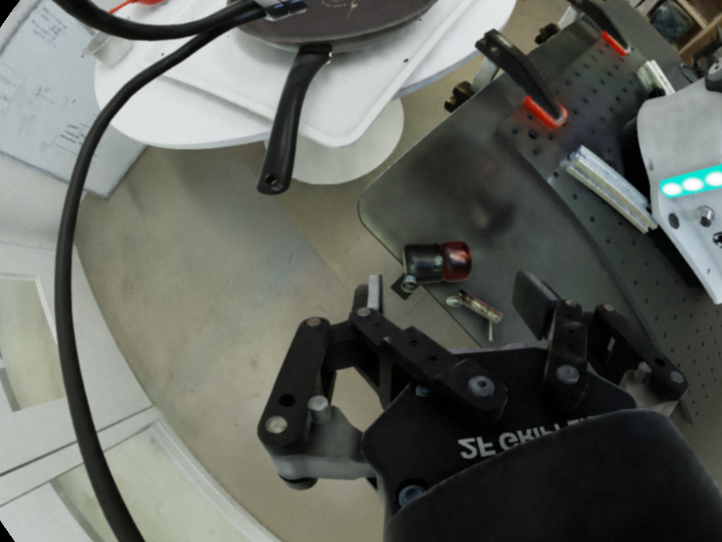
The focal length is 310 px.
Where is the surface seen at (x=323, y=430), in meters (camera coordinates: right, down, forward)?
(-0.010, 0.042, 0.075)

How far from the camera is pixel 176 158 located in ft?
3.77

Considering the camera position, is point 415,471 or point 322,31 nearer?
point 415,471

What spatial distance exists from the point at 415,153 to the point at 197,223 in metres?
1.13

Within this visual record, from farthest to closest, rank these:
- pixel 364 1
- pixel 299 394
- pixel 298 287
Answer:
pixel 298 287
pixel 364 1
pixel 299 394

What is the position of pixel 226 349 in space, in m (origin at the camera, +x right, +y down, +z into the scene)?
(-0.514, 0.297, 1.080)

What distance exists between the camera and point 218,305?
1.09 m

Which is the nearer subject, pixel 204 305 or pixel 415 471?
pixel 415 471

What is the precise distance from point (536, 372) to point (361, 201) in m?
0.19

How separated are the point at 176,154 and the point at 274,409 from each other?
145.7 centimetres

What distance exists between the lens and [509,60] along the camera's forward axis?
20.1 centimetres

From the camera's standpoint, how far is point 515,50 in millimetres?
193

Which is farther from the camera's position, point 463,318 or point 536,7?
point 536,7

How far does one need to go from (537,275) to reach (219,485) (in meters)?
1.48

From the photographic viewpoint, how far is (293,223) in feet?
3.56

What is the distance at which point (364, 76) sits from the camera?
33.0 cm

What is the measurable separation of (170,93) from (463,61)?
0.43 metres

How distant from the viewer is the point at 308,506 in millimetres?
1020

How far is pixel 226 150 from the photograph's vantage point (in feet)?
3.70

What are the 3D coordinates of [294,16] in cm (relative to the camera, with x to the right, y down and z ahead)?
(-10.2, -37.1, 34.0)

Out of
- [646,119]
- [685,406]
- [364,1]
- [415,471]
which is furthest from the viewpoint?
[364,1]

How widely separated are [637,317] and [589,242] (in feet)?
0.33

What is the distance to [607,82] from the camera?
0.705 feet
